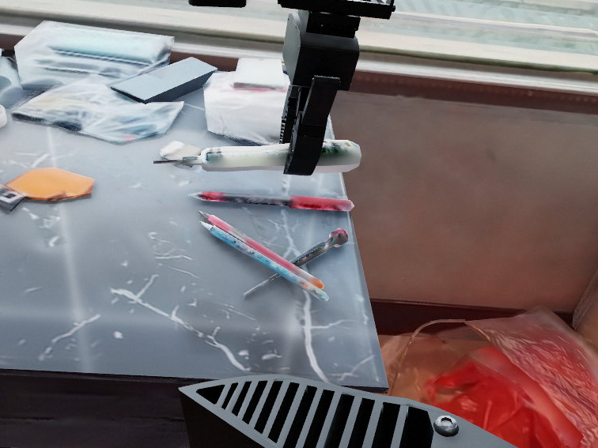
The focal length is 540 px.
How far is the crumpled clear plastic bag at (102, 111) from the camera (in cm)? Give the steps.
True size ≈ 17.0 cm
Edge pixels: (34, 97), (169, 126)
Size in the image = √((169 − 34)² + (126 − 97)²) = 138 px
Distance = focal length × true size / size in the image = 540 × 17.0 / 138 = 66.5 cm
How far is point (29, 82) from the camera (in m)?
0.700
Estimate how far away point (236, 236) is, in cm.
50.4
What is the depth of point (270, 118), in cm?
65.2
